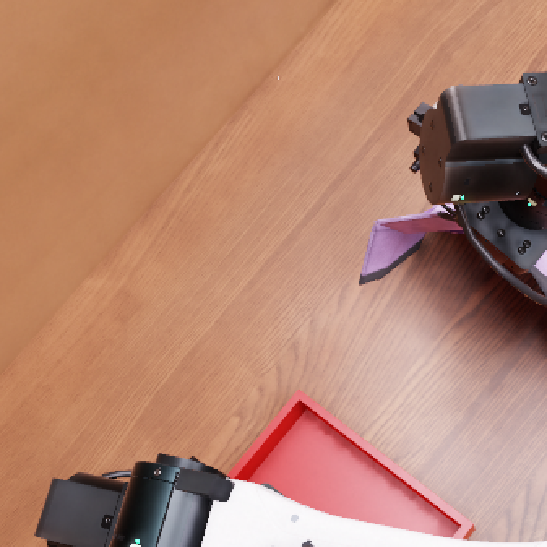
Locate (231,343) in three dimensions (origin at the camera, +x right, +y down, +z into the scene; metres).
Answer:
(-0.045, 0.077, 0.942)

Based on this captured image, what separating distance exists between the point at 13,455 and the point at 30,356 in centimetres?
11.4

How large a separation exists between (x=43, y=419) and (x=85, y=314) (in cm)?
12.7

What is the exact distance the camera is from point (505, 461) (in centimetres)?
81.5

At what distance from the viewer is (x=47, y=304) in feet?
3.267

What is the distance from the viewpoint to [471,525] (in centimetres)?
76.0

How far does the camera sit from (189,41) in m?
0.951

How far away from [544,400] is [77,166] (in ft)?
1.738

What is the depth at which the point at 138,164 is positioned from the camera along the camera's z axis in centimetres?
99.0

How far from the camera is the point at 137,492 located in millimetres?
441

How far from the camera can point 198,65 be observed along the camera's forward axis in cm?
97.9

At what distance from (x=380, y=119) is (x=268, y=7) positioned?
0.571 ft

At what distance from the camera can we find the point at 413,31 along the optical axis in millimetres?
1051

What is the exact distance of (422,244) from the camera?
934 mm

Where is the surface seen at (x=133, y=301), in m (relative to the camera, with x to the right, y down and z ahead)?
(-0.155, 0.033, 0.993)

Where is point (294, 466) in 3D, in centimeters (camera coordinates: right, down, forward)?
(2.1, 19.6, 86.2)
